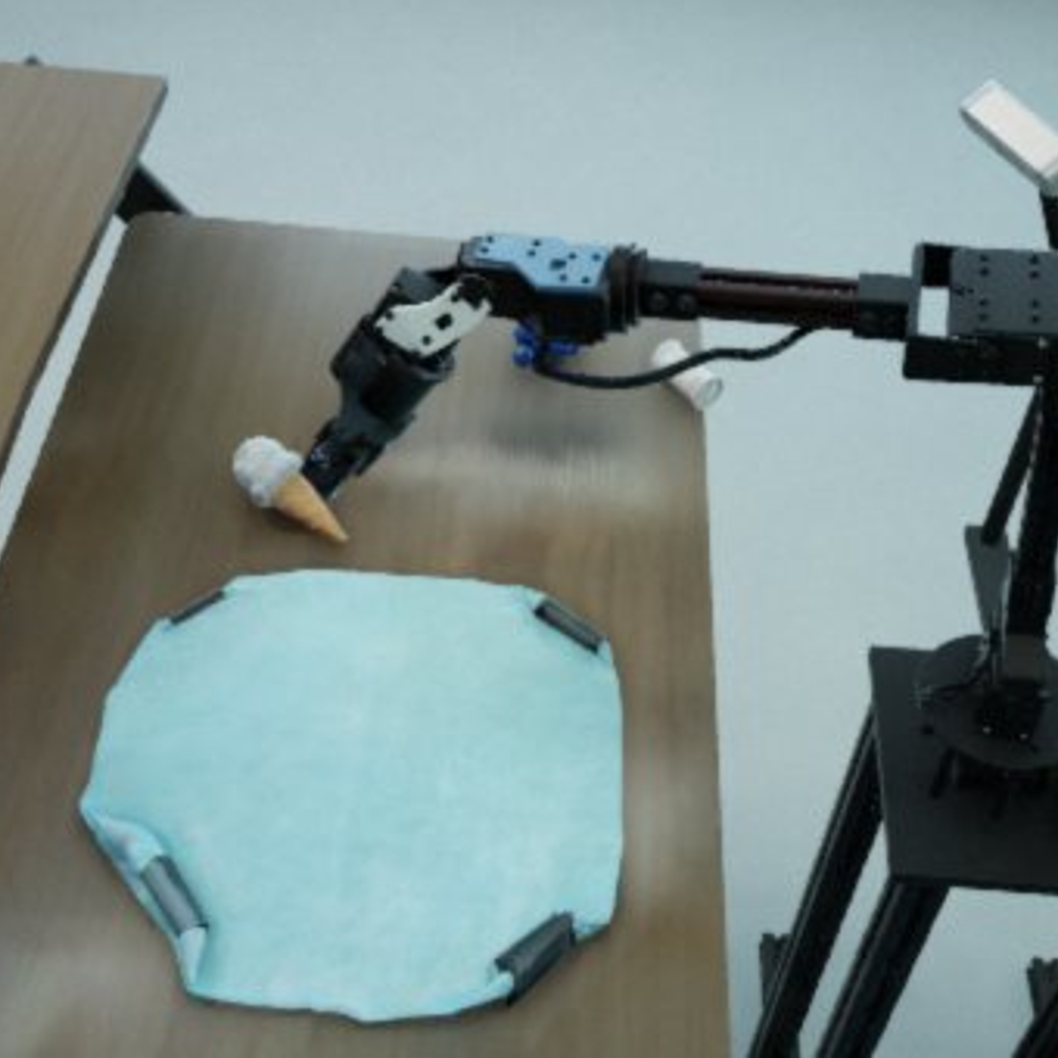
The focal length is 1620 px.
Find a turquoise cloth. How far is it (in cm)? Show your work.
Position in the image: (374, 860)
Edges: (90, 779), (621, 814)
Apparent size = √((621 - 90)² + (814 - 779)²) = 532 px
Actual size ≈ 30.9 cm
Distance = focal length · actual size / apparent size = 1620 · 30.9 / 532 = 94.1 cm
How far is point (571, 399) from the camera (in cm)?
121.2
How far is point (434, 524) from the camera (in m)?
1.11
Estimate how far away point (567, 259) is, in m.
0.83
